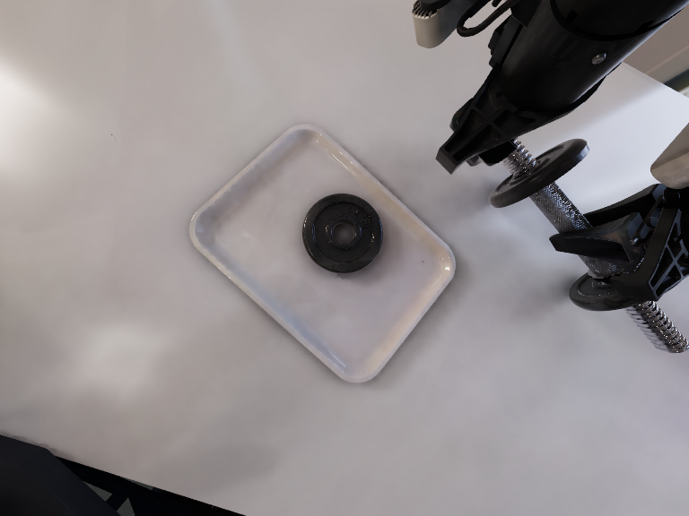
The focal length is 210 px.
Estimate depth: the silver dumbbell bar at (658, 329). Approximately 235 millimeters
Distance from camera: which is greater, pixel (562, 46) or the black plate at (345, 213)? The black plate at (345, 213)
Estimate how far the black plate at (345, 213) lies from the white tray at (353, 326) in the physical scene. Approximately 130 millimeters
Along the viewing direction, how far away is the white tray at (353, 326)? Approximately 244 millimeters
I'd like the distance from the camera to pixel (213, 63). Approximately 262 millimeters
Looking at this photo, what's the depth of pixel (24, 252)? Approximately 216 millimeters
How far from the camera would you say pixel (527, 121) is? Approximately 153 millimeters
